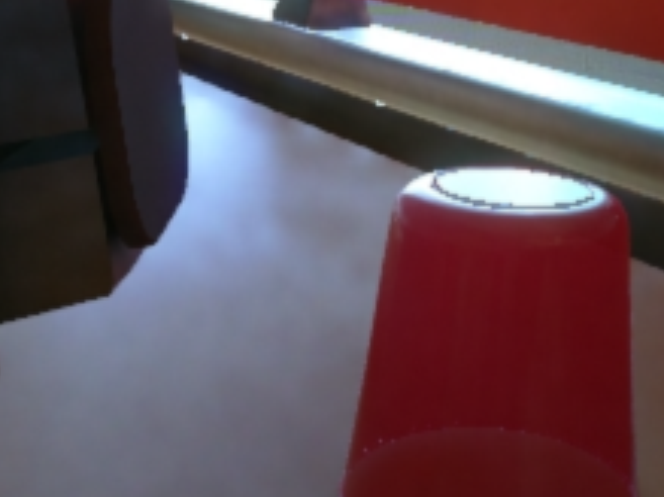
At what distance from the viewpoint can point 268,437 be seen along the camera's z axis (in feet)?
1.102

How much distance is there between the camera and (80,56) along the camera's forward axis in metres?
0.117

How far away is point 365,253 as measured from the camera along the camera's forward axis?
49.8 cm

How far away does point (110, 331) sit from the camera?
1.344 feet

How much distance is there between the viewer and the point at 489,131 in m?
0.609

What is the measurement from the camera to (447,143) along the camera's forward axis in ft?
2.250

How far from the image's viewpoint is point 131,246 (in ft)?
0.425

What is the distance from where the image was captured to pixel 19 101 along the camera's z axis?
0.115 metres

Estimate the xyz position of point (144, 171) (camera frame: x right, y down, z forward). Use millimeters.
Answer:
(-20, -8, 128)

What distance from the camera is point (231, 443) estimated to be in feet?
1.091
